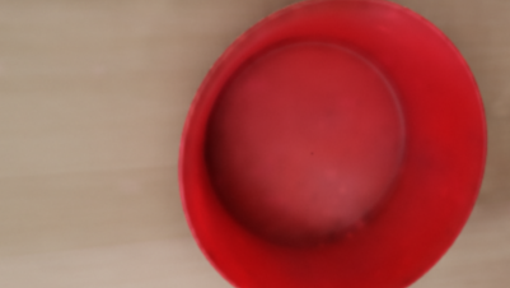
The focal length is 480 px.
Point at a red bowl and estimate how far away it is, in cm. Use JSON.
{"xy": [290, 125], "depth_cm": 21.1}
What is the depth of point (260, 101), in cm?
20.4
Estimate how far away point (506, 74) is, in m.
0.234
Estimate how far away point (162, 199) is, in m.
0.209
